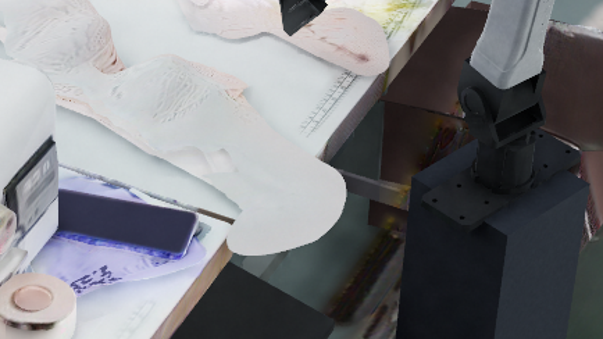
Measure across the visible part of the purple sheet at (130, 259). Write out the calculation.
True size ≈ 18.2 cm
Endpoints: (32, 269), (206, 252)
Size in the image = √((206 − 32)² + (269 − 252)²) = 175 px
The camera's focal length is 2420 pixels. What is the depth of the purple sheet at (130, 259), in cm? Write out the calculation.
Distance = focal length × true size / size in the image = 2420 × 18.2 / 175 = 251.7 cm
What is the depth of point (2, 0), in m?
2.820
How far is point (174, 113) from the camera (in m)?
2.681
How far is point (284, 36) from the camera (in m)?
2.878
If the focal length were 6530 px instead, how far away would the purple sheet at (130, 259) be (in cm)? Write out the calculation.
Distance = focal length × true size / size in the image = 6530 × 18.2 / 175 = 679.1 cm
